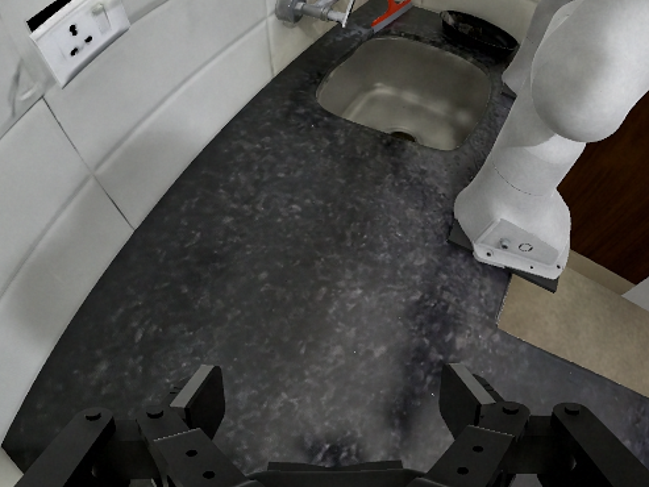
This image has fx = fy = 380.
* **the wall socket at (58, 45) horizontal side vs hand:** Left
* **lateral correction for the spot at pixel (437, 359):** Right
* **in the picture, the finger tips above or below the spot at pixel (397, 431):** Above
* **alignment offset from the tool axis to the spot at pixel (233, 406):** 13 cm left, 18 cm down
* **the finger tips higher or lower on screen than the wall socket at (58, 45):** Lower
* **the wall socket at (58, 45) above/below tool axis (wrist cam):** 26 cm up
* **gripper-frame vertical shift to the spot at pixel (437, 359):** 13 cm down
